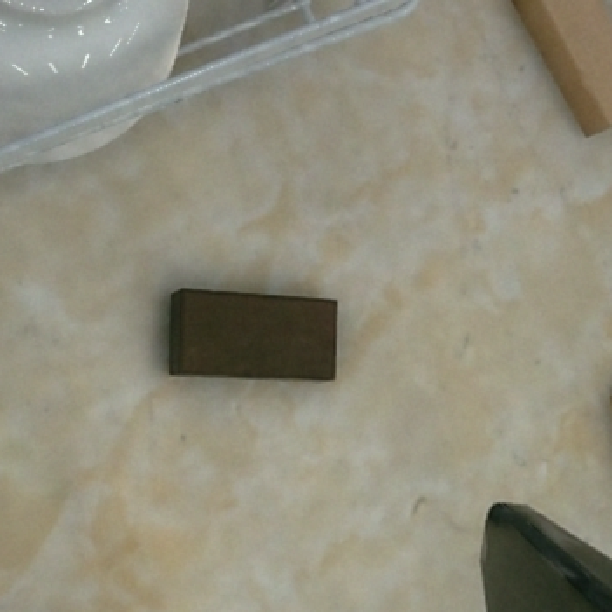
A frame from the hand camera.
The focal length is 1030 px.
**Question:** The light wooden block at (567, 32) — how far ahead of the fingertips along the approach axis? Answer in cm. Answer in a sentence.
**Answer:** In the gripper's forward direction, the gap from the tips to the light wooden block at (567, 32) measures 29.4 cm.

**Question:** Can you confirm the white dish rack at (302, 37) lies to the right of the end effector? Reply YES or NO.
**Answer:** YES

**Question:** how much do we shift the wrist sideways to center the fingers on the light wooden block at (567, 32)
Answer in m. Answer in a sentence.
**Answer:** I need to move sideways to line up with the light wooden block at (567, 32), and the move is 0.140 m right.

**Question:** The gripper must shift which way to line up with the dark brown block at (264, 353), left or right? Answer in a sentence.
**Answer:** The dark brown block at (264, 353) is positioned to the gripper's right.

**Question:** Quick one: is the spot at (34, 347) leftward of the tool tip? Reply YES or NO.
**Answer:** YES

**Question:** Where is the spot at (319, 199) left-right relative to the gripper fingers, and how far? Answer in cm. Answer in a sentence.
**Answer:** In the left-right direction, the spot at (319, 199) is displaced from the claw by 4.1 cm right.

